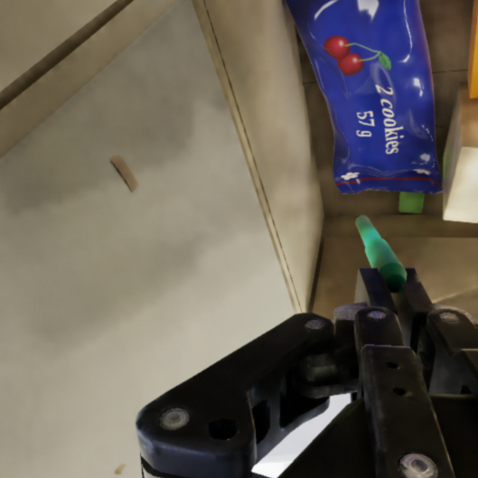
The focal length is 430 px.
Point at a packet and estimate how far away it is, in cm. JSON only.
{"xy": [384, 87], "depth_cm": 20.8}
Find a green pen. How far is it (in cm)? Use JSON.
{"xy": [379, 251], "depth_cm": 17.6}
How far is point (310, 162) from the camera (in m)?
0.276
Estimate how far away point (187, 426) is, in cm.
8.2
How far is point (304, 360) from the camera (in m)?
0.116
